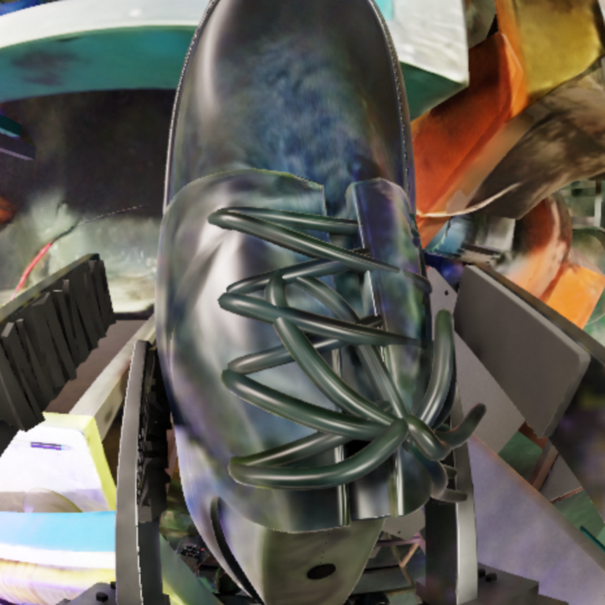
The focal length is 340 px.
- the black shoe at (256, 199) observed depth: 63 millimeters
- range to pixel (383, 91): 102 millimeters
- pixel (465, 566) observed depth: 67 millimeters
